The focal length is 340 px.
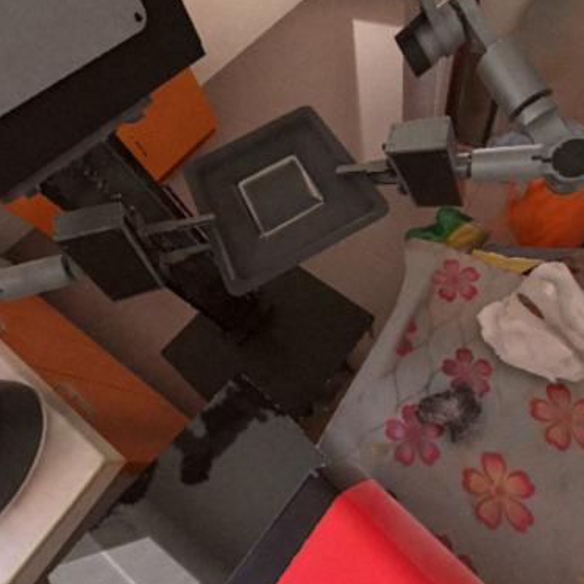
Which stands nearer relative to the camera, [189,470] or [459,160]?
[459,160]

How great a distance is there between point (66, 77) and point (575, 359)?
667 mm

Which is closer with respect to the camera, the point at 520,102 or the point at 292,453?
the point at 520,102

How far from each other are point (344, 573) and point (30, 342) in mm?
1099

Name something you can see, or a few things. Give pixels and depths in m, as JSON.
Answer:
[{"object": "white cloth", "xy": [517, 331], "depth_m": 0.465}, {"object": "steel wool scourer", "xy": [456, 413], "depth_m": 0.464}]

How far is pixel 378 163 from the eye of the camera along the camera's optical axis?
1.537 feet

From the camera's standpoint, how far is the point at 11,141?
0.935ft

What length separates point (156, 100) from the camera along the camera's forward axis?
5.744 feet

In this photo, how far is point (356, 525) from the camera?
223mm

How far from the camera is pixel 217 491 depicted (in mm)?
503

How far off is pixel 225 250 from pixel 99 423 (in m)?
0.525

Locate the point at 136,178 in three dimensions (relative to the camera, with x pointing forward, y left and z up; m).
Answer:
(0.668, 0.265, 0.221)

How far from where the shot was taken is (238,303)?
1.112 meters

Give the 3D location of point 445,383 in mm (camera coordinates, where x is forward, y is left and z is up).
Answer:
(523, -266, -143)

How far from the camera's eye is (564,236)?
2.582ft

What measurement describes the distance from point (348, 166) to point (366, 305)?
37.25 inches

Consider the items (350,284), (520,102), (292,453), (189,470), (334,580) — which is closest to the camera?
(334,580)

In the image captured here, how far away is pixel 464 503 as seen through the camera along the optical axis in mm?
456
